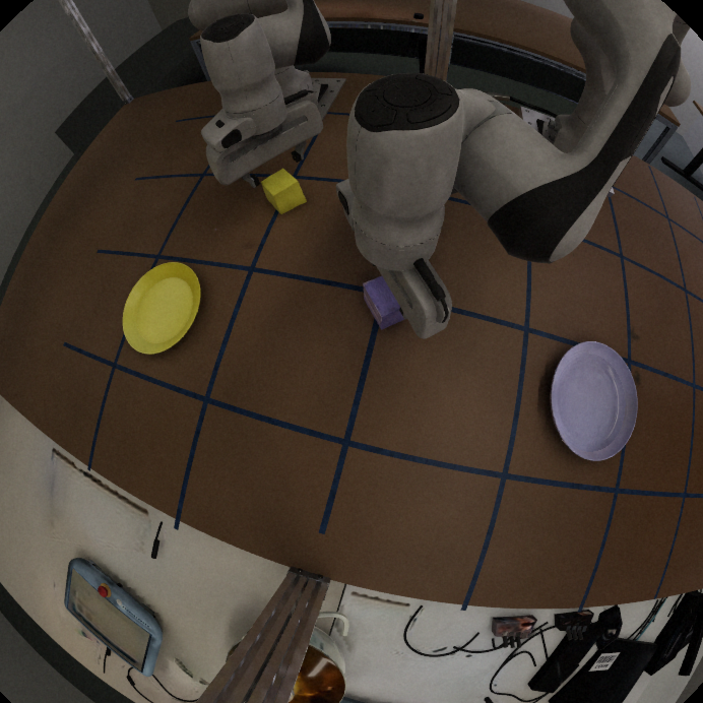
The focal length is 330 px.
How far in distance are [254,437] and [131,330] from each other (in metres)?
0.332

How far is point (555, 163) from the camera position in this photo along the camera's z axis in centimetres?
18.1

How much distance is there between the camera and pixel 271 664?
19.5 centimetres

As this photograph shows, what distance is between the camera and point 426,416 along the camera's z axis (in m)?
0.485

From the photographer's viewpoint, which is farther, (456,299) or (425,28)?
(425,28)

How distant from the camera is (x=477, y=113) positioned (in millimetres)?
194

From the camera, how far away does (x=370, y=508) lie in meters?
0.454

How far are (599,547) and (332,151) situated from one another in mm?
959

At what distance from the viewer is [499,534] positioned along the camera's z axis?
42.7cm

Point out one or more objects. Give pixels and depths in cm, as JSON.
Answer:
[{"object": "yellow block", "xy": [279, 192], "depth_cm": 54.5}, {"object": "small hub", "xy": [521, 629], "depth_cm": 40.3}, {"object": "yellow plate", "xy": [170, 294], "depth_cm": 56.7}, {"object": "blue teach pendant", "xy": [96, 594], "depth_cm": 43.5}, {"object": "white pot", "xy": [321, 638], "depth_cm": 41.1}, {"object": "light purple plate", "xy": [591, 396], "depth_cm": 46.8}]

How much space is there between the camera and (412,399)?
1.618 feet

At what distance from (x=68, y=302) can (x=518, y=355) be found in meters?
0.985

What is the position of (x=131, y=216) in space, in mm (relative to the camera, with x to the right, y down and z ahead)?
(-541, -338, 643)

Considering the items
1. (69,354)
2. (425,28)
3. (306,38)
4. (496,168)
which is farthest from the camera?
(425,28)

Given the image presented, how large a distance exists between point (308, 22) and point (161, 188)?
554 millimetres

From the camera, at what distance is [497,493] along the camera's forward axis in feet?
1.462

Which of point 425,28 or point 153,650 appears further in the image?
point 425,28

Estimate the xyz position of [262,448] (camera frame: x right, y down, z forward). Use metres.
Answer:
(-0.139, 0.151, 0.486)
